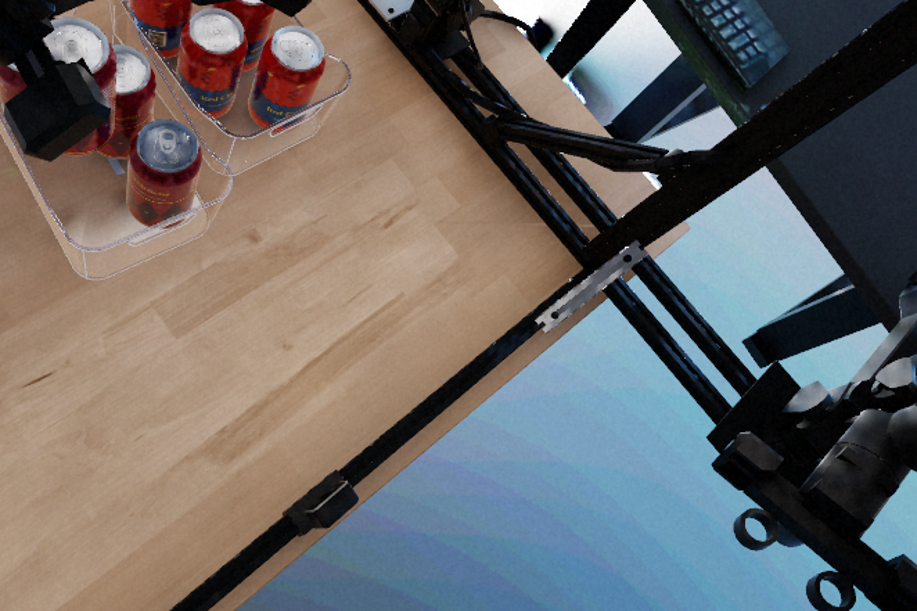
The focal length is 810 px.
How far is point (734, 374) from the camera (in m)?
0.932
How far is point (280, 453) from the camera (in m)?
0.770
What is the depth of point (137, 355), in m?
0.771
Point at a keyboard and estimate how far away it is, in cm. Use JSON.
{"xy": [730, 39], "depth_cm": 112.9}
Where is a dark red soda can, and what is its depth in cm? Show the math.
Pixel: (157, 172)
Edges: (127, 171), (199, 175)
Size in pixels = sqrt((199 - 127)^2 + (175 - 171)^2) = 72 px
Actual size: about 6.5 cm
Distance from the camera = focal length * actual size / size in pixels = 810 * 6.5 / 72 = 73.1 cm
